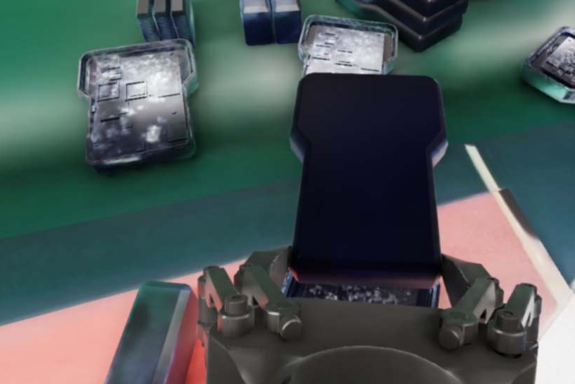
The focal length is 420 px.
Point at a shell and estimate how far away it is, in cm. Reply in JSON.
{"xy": [346, 232], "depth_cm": 21.7}
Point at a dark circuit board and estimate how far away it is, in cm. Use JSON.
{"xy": [134, 109], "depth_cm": 37.6}
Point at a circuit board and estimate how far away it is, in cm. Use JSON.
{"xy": [557, 64], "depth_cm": 45.2}
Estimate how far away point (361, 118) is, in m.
0.264
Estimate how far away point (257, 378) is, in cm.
10.3
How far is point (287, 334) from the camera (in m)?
0.114
